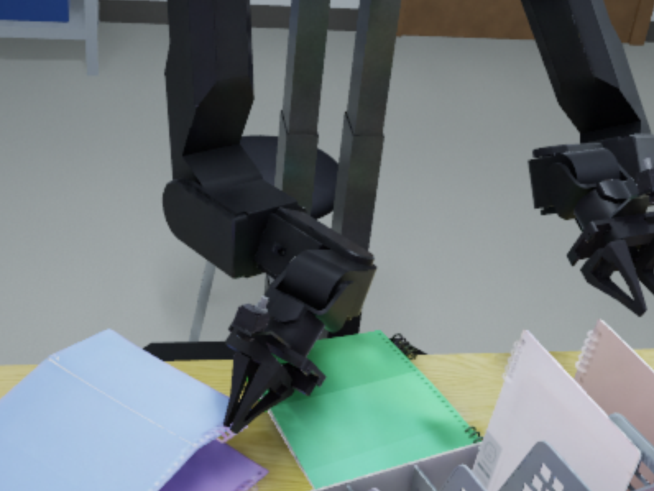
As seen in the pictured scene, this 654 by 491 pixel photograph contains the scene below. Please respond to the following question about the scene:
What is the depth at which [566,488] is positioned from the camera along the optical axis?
937 millimetres

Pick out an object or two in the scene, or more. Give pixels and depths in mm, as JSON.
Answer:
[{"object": "light blue spiral binder", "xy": [79, 442], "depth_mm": 1185}]

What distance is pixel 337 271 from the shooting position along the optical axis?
4.009 feet

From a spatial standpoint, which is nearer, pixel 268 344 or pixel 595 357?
pixel 595 357

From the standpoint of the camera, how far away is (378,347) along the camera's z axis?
1471 mm

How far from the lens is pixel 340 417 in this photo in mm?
1346

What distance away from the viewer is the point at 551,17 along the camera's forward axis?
1.426 m

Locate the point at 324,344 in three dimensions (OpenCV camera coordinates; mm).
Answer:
(-3, 124, 1458)

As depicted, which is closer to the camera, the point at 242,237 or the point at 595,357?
the point at 595,357

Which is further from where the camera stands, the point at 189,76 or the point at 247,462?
the point at 189,76

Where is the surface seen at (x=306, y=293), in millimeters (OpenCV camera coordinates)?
(-22, 50, 1224)

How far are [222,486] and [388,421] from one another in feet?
0.719

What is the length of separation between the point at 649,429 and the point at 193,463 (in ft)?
1.635

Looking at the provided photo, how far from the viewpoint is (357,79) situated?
161.4 centimetres

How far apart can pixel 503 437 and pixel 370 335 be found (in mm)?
384

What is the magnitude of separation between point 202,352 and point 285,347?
1031 millimetres

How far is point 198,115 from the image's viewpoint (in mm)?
1402

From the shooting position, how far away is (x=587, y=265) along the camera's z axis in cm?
123.3
